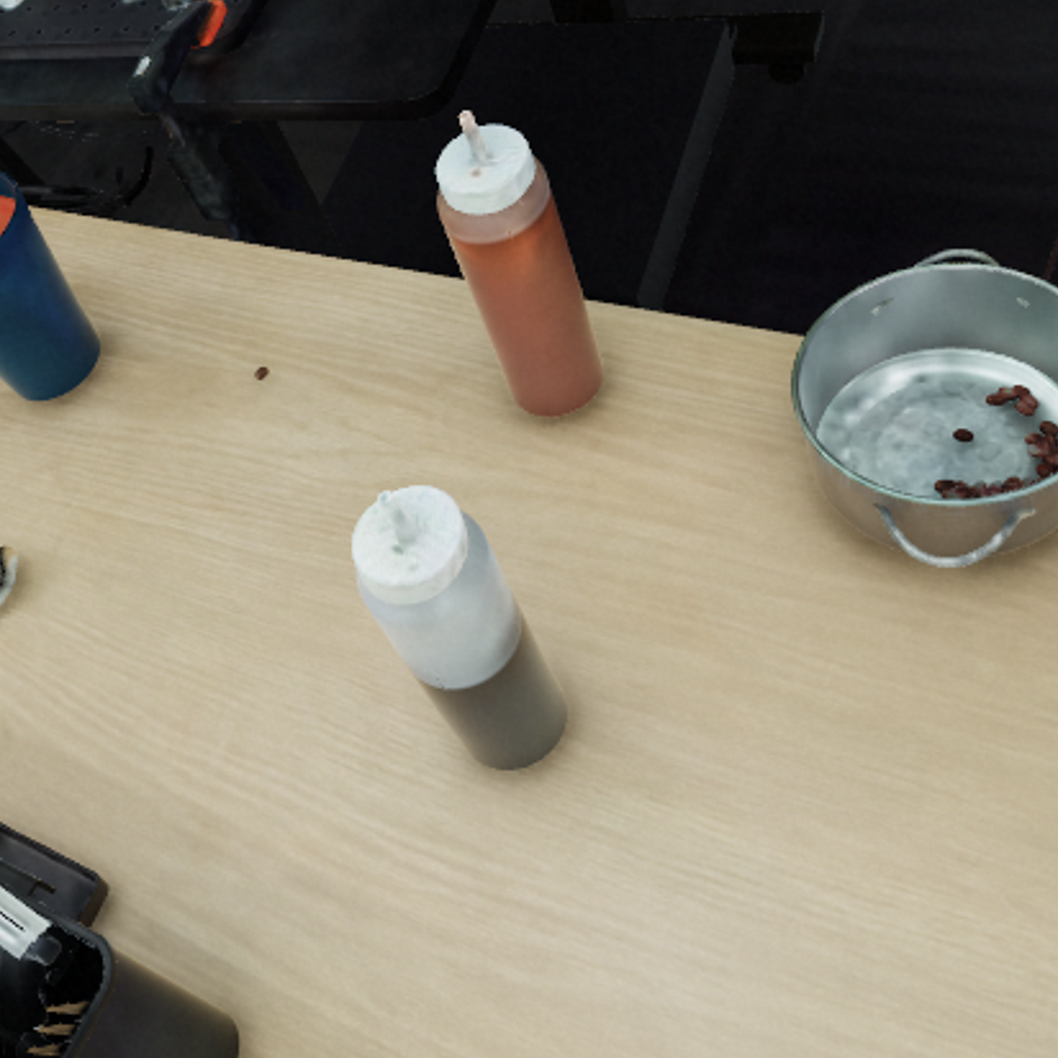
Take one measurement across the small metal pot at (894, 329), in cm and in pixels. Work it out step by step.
Real size ≈ 12.7 cm
Opposite edges: (886, 546), (1012, 270)
Size in the image = √((1012 − 886)² + (546 − 270)²) = 303 px
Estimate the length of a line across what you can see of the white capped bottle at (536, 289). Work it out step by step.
Real size ≈ 4.6 cm
Opposite edges: (477, 309), (577, 277)
Size in the image = √((577 − 477)² + (309 − 277)²) = 105 px
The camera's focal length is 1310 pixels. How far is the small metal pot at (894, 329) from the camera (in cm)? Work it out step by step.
Depth = focal length × real size ÷ size in the image = 1310 × 12.7 ÷ 303 = 54.9 cm
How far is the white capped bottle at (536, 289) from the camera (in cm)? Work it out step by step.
Depth = focal length × real size ÷ size in the image = 1310 × 4.6 ÷ 105 = 57.4 cm
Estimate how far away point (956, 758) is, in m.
0.49
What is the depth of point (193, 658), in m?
0.63
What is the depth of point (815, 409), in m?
0.58
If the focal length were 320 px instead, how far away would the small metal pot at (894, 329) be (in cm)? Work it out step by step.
Depth = focal length × real size ÷ size in the image = 320 × 12.7 ÷ 303 = 13.4 cm
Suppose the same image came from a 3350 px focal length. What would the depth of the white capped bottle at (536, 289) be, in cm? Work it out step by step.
Depth = focal length × real size ÷ size in the image = 3350 × 4.6 ÷ 105 = 146.8 cm
